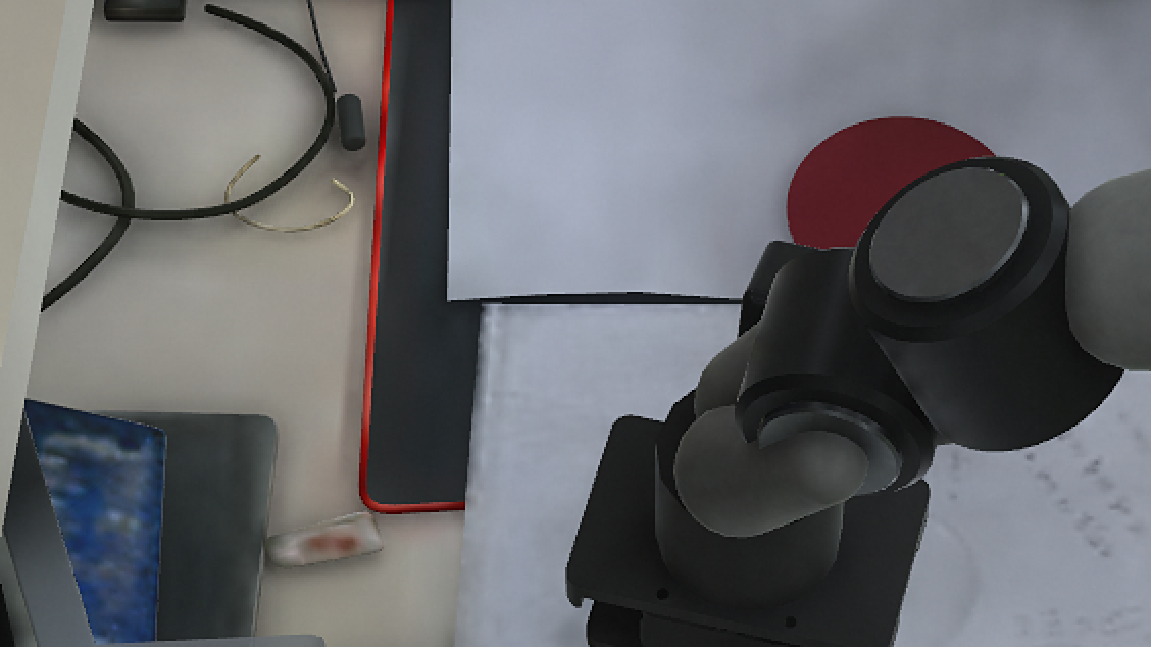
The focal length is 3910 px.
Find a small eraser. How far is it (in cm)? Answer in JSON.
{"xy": [305, 548], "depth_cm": 140.0}
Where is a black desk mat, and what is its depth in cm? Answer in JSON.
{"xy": [415, 103], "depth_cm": 151.7}
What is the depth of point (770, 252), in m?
1.255
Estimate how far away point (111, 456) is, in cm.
138.8
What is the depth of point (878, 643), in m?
1.181
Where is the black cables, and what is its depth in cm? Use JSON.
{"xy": [143, 215], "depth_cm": 148.1}
